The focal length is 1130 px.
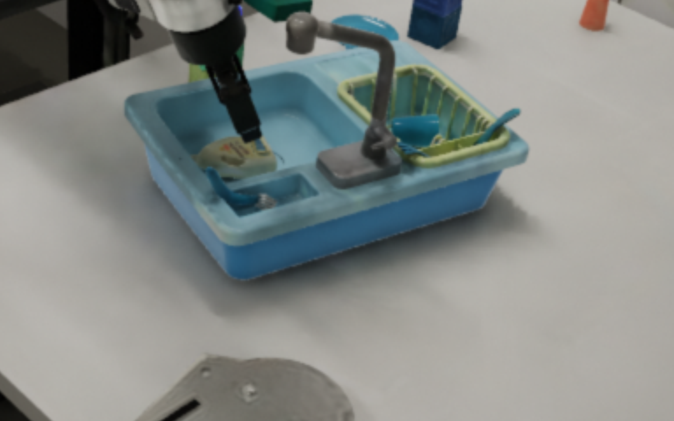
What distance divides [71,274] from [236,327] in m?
0.182

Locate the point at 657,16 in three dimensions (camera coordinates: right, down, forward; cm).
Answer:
(51.4, -31.1, 180.2)

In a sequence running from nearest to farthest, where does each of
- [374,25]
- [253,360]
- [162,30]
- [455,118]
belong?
[253,360] → [455,118] → [374,25] → [162,30]

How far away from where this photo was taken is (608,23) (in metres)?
1.774

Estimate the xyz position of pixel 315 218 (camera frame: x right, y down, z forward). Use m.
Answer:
(-0.022, 0.008, 1.140)

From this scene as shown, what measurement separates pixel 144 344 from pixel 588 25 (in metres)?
0.963

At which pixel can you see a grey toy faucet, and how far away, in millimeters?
(341, 174), 1165 millimeters

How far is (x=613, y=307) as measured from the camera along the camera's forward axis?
1.216m

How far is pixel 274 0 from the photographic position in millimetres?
1075

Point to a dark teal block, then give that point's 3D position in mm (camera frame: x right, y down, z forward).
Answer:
(441,35), at (151, -252, 1625)

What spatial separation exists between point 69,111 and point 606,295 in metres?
0.682

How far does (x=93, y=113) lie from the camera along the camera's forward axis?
4.605 ft

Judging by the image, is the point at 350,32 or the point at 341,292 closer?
the point at 350,32

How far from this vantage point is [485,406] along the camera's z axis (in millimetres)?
1078

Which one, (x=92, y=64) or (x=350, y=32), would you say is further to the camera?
(x=92, y=64)

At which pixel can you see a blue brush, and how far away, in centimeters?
[258, 200], 114.7 centimeters

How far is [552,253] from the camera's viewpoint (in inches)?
50.43

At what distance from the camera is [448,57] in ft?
5.334

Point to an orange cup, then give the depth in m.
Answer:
(594, 16), 1.733 m

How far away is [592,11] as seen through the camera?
5.679 ft

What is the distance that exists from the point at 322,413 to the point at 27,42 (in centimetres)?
220.4

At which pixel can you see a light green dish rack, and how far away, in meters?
(443, 155), 1.226 meters
